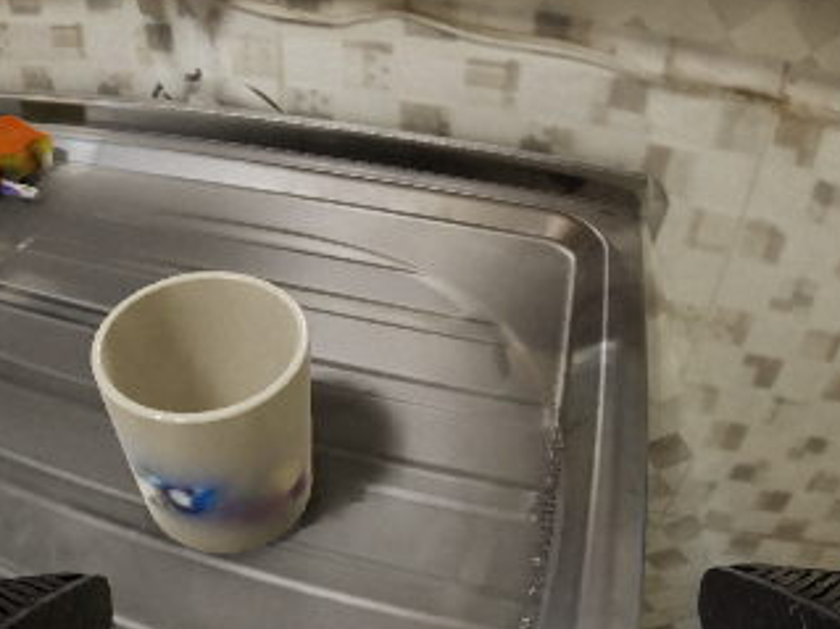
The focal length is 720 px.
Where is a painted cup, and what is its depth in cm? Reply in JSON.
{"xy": [238, 351], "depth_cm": 29.2}
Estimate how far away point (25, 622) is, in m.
0.07
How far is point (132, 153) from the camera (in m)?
0.52
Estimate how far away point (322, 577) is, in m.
0.26
